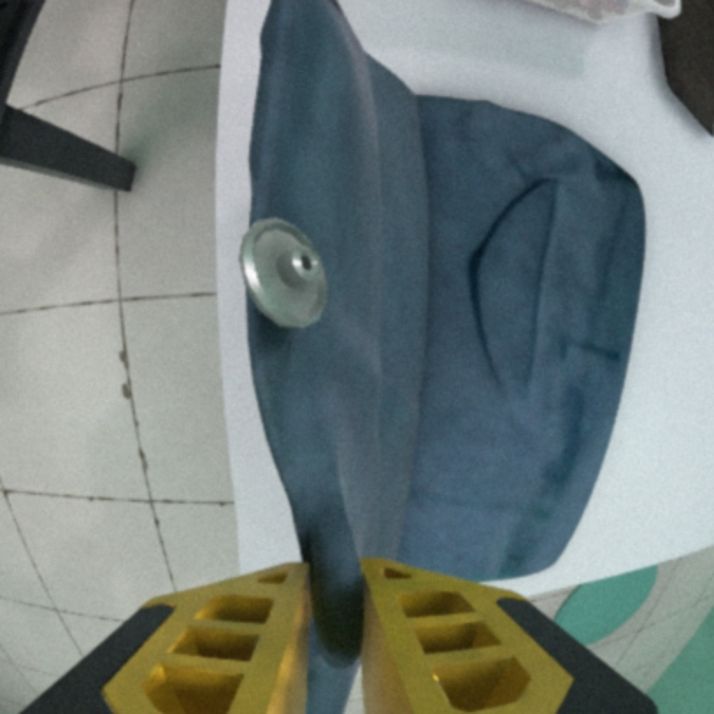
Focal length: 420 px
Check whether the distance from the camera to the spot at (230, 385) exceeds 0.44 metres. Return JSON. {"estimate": false}
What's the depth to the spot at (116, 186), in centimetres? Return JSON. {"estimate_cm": 43.8}
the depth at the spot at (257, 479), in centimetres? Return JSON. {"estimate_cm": 26.5}
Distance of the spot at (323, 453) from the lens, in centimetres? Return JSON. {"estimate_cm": 8.3}
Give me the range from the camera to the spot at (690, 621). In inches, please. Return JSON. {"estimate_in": 40.1}
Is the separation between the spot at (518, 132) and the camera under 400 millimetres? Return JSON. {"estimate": true}
